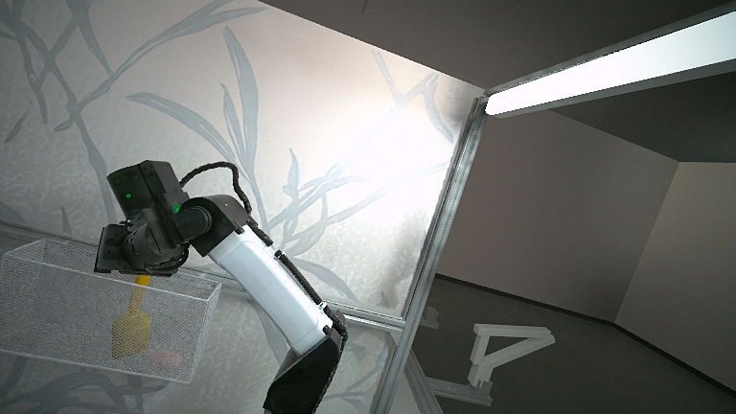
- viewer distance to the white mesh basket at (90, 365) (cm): 63
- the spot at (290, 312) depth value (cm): 45
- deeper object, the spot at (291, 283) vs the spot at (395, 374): spot at (395, 374)
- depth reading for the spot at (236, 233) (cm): 44
